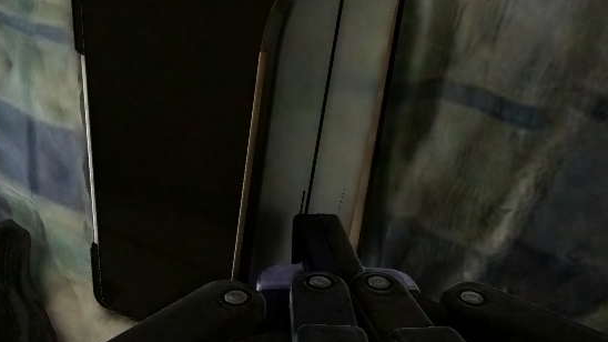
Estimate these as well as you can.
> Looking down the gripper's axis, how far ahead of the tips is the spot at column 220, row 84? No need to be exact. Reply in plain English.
The forward offset of the spot at column 220, row 84 from the gripper's fingertips along the approach axis is 24cm.
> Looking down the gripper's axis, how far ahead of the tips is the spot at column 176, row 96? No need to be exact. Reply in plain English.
The forward offset of the spot at column 176, row 96 from the gripper's fingertips along the approach axis is 26cm.
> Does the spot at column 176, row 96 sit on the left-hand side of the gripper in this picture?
yes
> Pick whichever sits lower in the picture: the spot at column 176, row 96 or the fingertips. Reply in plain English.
The fingertips are lower in the picture.
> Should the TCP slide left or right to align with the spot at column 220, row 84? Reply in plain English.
To center on the spot at column 220, row 84, the arm must translate left.
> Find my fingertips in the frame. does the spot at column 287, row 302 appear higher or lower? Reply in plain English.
The spot at column 287, row 302 is lower in the frame.
